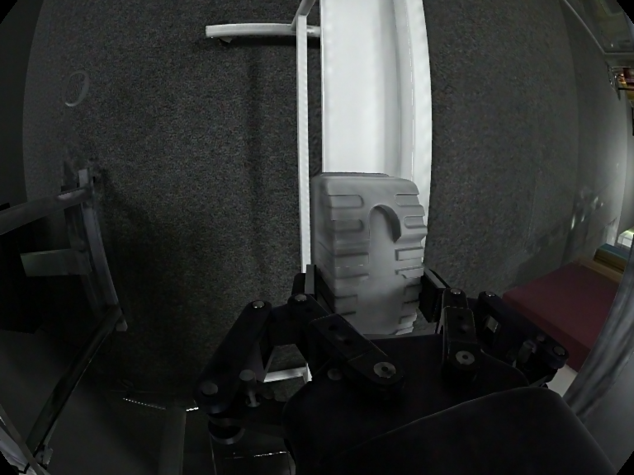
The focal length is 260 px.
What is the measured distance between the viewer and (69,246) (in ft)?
2.267

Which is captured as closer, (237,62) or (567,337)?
(237,62)

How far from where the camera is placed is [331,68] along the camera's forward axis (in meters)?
0.192

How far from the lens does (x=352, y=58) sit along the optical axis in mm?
193

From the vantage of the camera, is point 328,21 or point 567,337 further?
point 567,337

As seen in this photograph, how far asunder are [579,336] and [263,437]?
193.0 centimetres

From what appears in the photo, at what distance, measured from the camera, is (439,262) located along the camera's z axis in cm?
116.0

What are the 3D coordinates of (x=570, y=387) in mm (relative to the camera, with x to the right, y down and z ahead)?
(123, 73, 69)

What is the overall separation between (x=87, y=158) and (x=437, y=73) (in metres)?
1.385

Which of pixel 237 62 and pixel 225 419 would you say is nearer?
pixel 225 419

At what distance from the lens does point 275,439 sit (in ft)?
4.164

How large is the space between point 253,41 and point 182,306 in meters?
0.980

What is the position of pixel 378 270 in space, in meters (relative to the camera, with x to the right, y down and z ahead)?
(0.032, 0.017, 0.134)

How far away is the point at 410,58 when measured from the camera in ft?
0.605

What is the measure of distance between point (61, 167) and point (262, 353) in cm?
107.3

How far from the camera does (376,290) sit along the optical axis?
136 millimetres

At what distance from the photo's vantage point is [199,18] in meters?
0.605
